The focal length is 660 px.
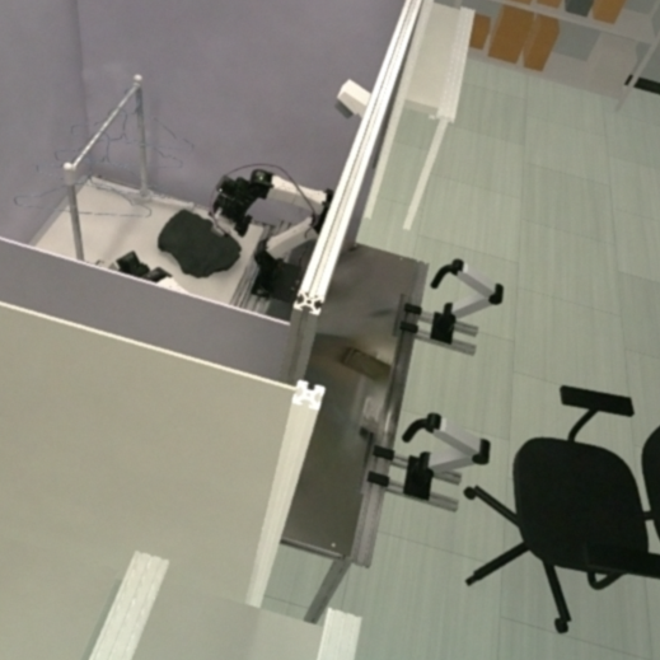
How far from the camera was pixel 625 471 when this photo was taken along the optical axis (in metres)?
2.45

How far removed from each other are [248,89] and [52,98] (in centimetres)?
63.7

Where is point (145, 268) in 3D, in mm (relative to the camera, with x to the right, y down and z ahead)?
(-495, -164, 1765)

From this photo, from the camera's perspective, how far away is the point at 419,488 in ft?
6.37

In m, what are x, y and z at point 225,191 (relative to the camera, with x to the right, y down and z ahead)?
(-0.322, -0.428, 2.032)

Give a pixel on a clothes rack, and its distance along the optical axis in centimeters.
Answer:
[80,254], 202.4 centimeters

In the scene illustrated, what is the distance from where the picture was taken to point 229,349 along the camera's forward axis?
1.16m

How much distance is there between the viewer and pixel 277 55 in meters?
2.08

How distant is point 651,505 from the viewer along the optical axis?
2265 mm

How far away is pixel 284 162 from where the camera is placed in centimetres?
236.7

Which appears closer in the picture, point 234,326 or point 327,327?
point 234,326

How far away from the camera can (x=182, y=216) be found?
7.840ft

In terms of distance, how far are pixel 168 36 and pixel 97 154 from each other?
2.060 feet

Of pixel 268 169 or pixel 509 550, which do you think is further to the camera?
pixel 509 550

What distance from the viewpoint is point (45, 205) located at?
7.588 ft

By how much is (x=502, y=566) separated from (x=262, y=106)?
6.314ft

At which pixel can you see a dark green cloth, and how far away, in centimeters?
(197,257), 232.7 centimeters

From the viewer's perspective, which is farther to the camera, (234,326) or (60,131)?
(60,131)

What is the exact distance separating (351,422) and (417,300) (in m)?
0.61
